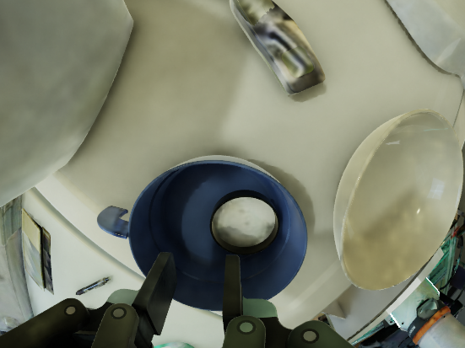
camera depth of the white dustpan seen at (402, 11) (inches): 4
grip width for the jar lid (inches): 2
